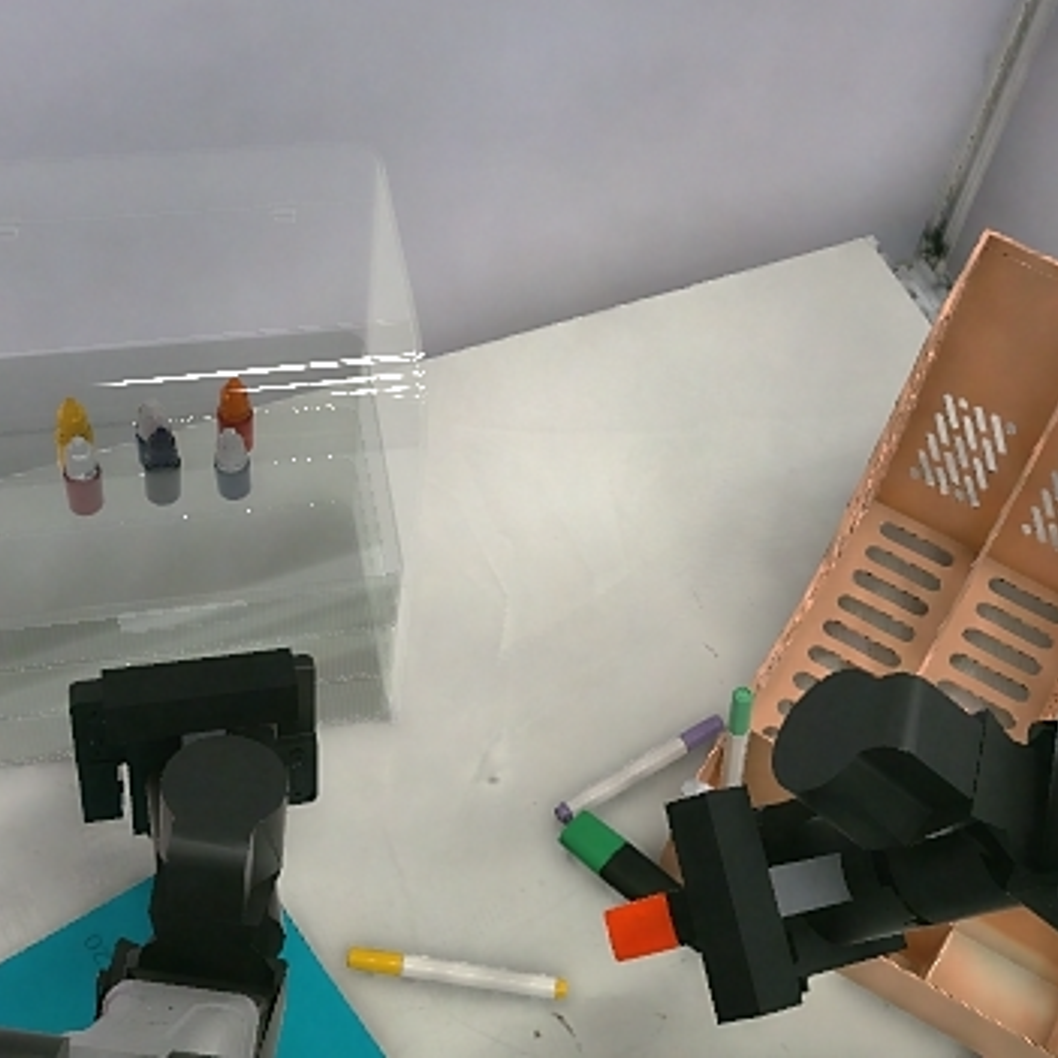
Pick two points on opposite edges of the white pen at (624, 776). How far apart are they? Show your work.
True size ~ 9.4 cm
Edges: (557, 816), (684, 742)
Apparent size = sqrt((684 - 557)**2 + (816 - 742)**2) = 147 px
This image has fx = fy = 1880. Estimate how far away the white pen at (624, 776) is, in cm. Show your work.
Distance from the camera = focal length * true size / apparent size = 1880 * 9.4 / 147 = 120.2 cm
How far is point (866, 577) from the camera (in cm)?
126.3
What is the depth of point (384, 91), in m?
1.143
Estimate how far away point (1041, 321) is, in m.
1.106
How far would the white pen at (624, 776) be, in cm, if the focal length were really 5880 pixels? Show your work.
Distance from the camera = focal length * true size / apparent size = 5880 * 9.4 / 147 = 376.0 cm
